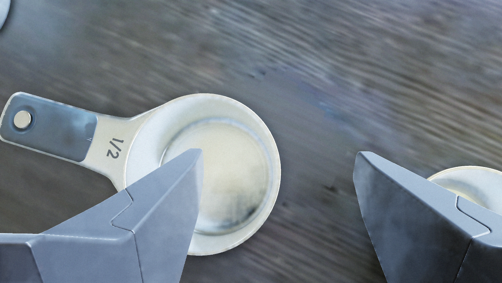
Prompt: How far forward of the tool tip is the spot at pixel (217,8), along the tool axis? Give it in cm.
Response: 11.9 cm

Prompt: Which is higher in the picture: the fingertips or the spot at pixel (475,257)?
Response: the fingertips

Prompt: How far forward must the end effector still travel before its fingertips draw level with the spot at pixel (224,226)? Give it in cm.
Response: 4.5 cm

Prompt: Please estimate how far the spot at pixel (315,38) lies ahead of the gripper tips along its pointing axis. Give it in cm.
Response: 10.4 cm

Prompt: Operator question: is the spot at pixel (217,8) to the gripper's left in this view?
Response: yes

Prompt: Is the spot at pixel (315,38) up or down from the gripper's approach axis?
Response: up

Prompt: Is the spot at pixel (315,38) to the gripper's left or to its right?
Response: right

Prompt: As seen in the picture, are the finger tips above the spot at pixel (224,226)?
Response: yes

